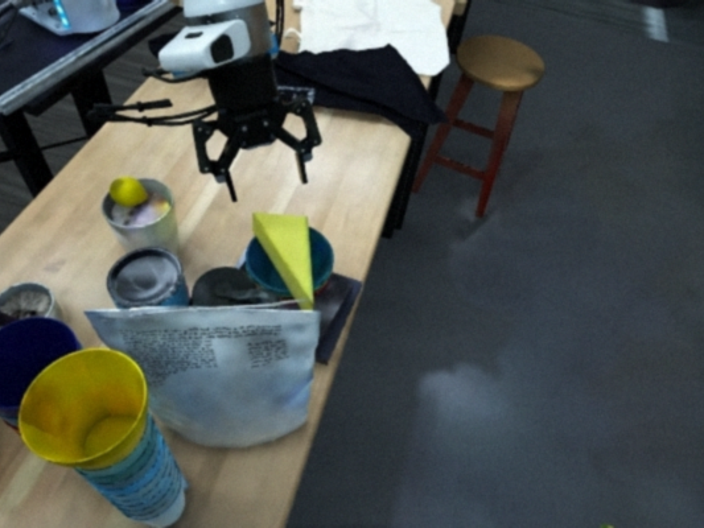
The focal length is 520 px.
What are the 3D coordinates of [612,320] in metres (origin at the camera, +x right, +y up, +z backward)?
(1.046, -0.226, -2.121)

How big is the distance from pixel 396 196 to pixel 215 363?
1.59 meters

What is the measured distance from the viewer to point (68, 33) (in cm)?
113.2

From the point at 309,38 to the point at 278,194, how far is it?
52.0 cm

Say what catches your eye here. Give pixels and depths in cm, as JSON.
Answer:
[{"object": "white printed bag", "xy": [252, 383], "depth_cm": 55.8}, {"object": "black shirt", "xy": [365, 71], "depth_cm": 118.0}, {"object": "yellow wedge block", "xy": [278, 243], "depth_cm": 67.2}, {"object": "yellow cup", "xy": [110, 405], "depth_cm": 44.1}, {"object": "stool", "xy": [494, 53], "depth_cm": 201.2}]

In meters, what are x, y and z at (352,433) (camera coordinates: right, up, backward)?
(0.000, -0.567, -1.731)

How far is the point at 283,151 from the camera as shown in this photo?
3.375 feet

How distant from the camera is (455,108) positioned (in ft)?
6.83

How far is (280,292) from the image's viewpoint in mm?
674

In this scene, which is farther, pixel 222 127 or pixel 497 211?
pixel 497 211

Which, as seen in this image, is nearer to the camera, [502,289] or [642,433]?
[642,433]

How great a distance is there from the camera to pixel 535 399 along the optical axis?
187.8 centimetres

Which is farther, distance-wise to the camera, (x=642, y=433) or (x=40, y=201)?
(x=642, y=433)

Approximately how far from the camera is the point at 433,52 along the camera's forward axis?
4.240 ft

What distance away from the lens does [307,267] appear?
653 mm

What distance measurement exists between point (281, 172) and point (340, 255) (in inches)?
8.91

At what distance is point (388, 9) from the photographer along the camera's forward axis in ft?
4.60

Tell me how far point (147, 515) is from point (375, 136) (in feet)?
2.66
